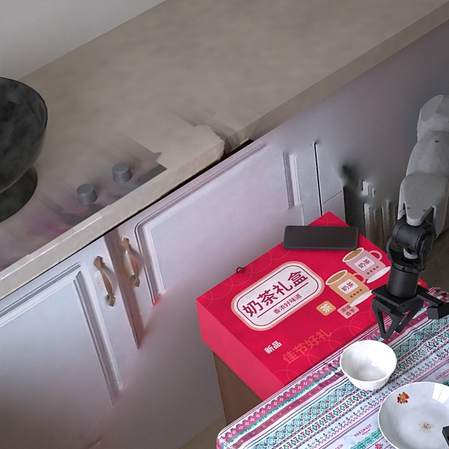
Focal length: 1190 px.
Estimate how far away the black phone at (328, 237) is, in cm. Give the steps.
Physical size ≈ 16.6 cm
Opposite edges: (283, 237), (357, 238)
Apparent size = √((357 - 283)² + (238 - 237)²) = 74 px
Depth = focal length · physical size / apparent size = 1190 · 16.6 / 74 = 266.9 cm
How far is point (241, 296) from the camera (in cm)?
255.7
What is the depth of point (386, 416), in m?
2.245
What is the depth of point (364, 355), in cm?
235.3
